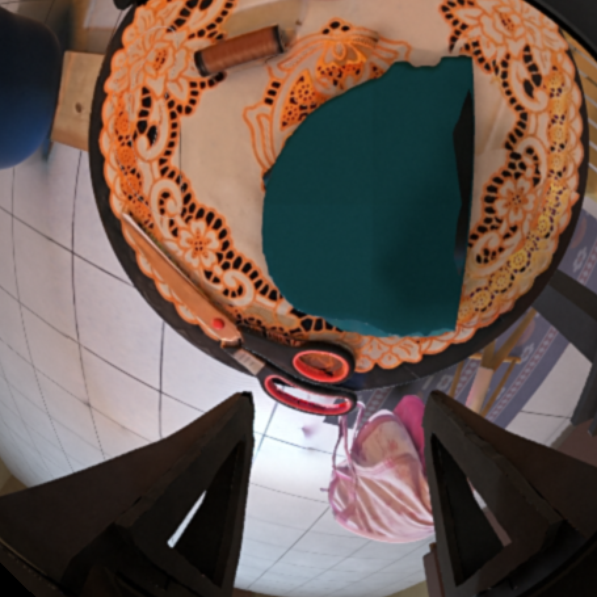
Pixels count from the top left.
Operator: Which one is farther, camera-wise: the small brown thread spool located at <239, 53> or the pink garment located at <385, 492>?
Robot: The pink garment.
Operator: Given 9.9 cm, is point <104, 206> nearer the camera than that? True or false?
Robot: False.
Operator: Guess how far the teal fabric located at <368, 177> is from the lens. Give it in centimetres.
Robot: Around 18.2 cm.
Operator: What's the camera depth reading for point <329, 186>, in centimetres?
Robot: Around 18.9 cm.
